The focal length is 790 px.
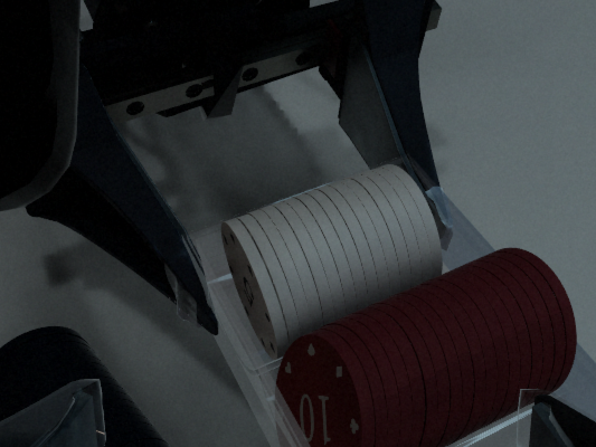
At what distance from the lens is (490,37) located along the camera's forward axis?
408mm

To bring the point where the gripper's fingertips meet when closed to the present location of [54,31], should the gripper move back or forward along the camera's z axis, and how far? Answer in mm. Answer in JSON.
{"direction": "back", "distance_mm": 107}

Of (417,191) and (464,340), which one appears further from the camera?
(417,191)

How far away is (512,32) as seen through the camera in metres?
0.410

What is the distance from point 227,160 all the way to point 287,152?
0.027 meters

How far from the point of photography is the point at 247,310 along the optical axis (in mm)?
221

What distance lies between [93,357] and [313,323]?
0.084m

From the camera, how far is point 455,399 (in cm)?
17.5

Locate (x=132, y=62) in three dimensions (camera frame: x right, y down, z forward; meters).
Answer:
(-0.052, -0.051, 0.250)

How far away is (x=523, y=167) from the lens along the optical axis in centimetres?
34.2

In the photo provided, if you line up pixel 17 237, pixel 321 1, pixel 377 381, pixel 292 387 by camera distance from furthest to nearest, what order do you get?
pixel 321 1 → pixel 17 237 → pixel 292 387 → pixel 377 381

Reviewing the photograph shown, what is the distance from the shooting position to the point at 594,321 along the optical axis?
28.6 cm

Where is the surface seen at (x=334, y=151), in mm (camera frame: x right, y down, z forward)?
(16, -32, 350)

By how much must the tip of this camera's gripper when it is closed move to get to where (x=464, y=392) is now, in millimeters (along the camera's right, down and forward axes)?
(34, 6, 51)

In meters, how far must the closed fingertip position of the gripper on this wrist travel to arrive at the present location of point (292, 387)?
0.070

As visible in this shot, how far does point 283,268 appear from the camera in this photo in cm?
19.2

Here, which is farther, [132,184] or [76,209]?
[76,209]

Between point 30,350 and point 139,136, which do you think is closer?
point 30,350

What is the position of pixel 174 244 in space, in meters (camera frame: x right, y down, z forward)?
(-0.033, 0.006, 0.215)

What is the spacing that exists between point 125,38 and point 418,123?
94 millimetres

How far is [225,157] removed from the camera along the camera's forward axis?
348mm

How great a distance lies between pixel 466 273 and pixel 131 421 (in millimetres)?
104

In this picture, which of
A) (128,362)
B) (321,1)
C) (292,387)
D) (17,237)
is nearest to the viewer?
(292,387)

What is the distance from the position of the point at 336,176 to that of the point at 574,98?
0.126 metres

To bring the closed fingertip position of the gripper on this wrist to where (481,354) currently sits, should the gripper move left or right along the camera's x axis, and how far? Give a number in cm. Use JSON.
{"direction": "right", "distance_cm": 3.9}

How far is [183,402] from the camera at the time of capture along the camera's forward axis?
0.266m

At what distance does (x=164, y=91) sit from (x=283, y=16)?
52mm
